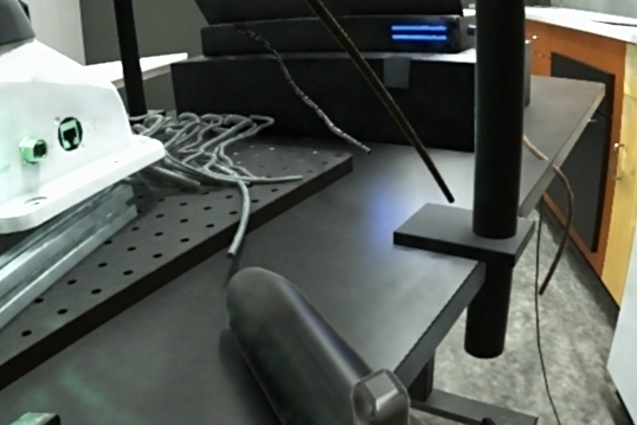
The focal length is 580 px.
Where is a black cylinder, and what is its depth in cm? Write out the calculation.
Location: (302, 373)
Endpoints: (280, 419), (369, 366)
Size in the image = √((369 - 280)² + (419 - 366)²) = 104 px
Actual size ≈ 3.7 cm
Distance from the camera = focal length × actual size / size in the image = 580 × 3.7 / 104 = 20.6 cm
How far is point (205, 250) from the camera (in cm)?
37.3
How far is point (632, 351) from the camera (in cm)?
114.7
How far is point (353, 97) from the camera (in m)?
0.592
